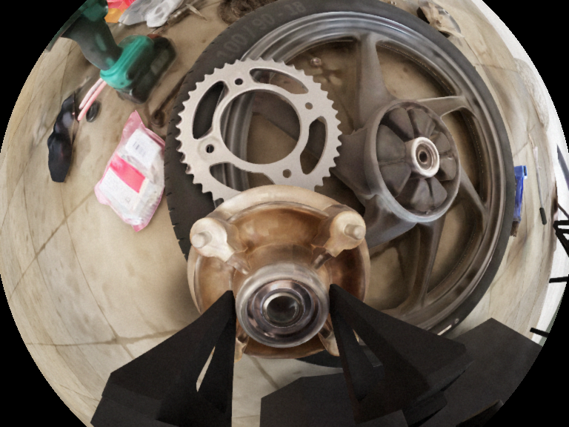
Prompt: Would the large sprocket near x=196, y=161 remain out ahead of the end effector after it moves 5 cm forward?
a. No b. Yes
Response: b. Yes

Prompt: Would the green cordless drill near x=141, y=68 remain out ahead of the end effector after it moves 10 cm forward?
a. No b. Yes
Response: b. Yes

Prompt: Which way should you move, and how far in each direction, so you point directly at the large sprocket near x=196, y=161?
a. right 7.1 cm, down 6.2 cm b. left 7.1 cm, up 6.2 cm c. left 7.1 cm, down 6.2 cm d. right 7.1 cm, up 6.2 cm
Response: b. left 7.1 cm, up 6.2 cm

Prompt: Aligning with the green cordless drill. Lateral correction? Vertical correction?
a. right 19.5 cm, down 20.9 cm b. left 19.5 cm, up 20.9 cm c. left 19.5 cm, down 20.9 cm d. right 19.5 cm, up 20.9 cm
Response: b. left 19.5 cm, up 20.9 cm

